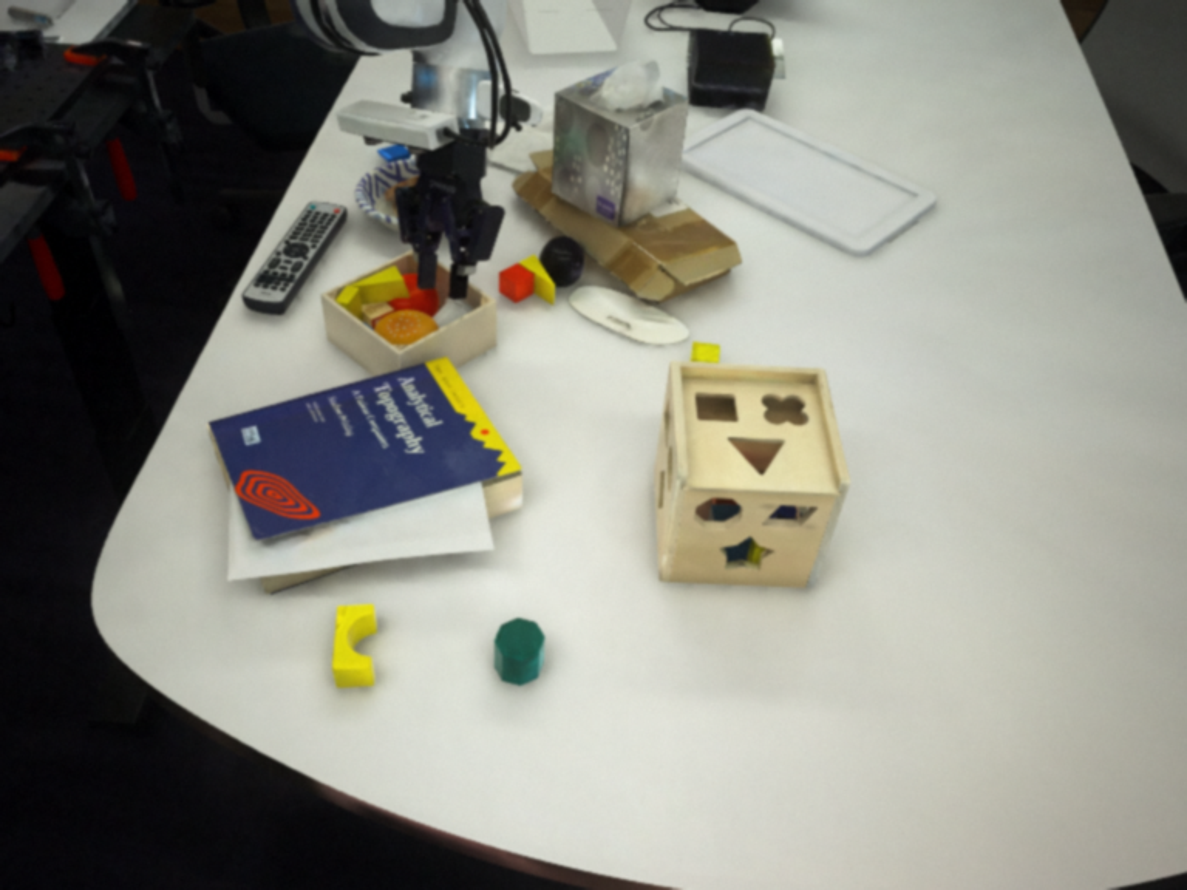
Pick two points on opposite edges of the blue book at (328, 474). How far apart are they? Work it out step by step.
True span ≈ 23.8 cm
Edges: (238, 500), (495, 429)
Span in pixels = √((495 − 238)² + (500 − 429)²) = 267 px
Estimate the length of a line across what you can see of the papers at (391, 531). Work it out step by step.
True span ≈ 21.8 cm
Edges: (228, 531), (491, 531)
Span in pixels = 491 − 228 = 263 px
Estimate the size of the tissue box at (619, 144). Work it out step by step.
True span ≈ 17.7 cm
Edges: (617, 227), (622, 66)
Span in pixels = √((622 − 617)² + (227 − 66)²) = 161 px
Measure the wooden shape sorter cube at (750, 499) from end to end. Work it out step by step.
True span ≈ 19.6 cm
Edges: (746, 585), (757, 364)
Span in pixels = √((757 − 746)² + (585 − 364)²) = 221 px
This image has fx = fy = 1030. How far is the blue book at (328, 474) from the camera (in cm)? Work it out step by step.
Depth = focal length × true span / span in pixels = 1030 × 23.8 / 267 = 91.8 cm
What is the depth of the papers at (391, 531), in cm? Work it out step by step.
Depth = focal length × true span / span in pixels = 1030 × 21.8 / 263 = 85.4 cm
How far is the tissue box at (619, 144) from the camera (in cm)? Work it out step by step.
Depth = focal length × true span / span in pixels = 1030 × 17.7 / 161 = 113.2 cm
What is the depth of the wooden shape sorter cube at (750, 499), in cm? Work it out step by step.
Depth = focal length × true span / span in pixels = 1030 × 19.6 / 221 = 91.3 cm
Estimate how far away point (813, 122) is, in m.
1.542
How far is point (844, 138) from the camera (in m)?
1.514
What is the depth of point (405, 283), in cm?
113.2
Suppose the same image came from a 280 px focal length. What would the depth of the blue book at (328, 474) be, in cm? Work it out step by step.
Depth = focal length × true span / span in pixels = 280 × 23.8 / 267 = 25.0 cm
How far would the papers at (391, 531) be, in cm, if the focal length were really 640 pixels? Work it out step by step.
Depth = focal length × true span / span in pixels = 640 × 21.8 / 263 = 53.0 cm
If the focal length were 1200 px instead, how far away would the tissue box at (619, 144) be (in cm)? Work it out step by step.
Depth = focal length × true span / span in pixels = 1200 × 17.7 / 161 = 131.9 cm
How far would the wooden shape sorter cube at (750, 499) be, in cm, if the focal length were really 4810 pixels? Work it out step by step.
Depth = focal length × true span / span in pixels = 4810 × 19.6 / 221 = 426.6 cm
